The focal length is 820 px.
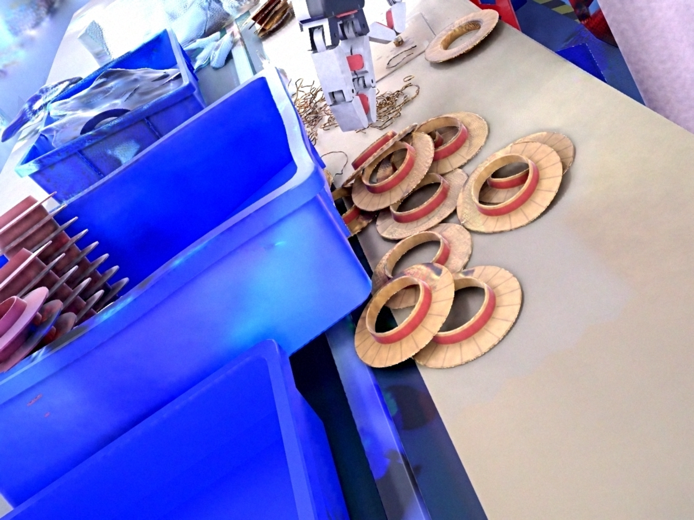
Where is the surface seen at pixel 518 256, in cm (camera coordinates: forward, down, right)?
(85.9, -0.4, 18.1)

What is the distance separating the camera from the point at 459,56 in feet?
4.283

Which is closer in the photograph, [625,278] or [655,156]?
[625,278]

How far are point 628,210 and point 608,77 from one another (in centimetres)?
191.6

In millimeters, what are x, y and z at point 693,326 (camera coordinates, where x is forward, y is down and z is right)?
(667, 55, 283)

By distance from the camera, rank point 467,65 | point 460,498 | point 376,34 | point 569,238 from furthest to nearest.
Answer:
1. point 376,34
2. point 467,65
3. point 569,238
4. point 460,498

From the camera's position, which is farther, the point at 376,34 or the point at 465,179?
the point at 376,34

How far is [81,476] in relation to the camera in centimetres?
86.7

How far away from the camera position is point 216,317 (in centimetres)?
88.3

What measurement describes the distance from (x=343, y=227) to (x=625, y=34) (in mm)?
686

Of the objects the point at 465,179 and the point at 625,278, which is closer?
the point at 625,278

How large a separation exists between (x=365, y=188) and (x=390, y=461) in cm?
45.4

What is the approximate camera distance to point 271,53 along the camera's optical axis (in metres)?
1.912

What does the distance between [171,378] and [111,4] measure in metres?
1.930

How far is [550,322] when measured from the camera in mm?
763

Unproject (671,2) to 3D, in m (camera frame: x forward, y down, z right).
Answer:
(1.297, -0.409, 0.515)

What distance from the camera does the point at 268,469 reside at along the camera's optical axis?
870 mm

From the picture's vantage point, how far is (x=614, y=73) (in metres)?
2.568

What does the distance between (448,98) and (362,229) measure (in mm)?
277

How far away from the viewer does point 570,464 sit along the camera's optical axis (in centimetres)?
63.9

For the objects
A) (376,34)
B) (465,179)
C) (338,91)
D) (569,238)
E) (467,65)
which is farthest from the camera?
(376,34)

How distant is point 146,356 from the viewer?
2.911 feet

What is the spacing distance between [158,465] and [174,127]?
1083 millimetres
